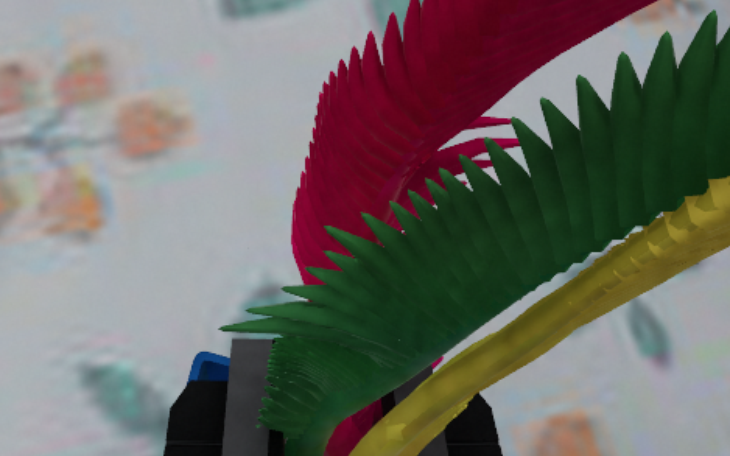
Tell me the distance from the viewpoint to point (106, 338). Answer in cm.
Around 29.1 cm

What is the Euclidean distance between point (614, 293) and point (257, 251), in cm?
Around 23.5 cm

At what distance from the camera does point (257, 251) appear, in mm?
Around 303 mm

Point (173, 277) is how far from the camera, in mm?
Around 298 mm

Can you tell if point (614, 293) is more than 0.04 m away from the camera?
Yes

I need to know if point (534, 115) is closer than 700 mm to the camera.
Yes

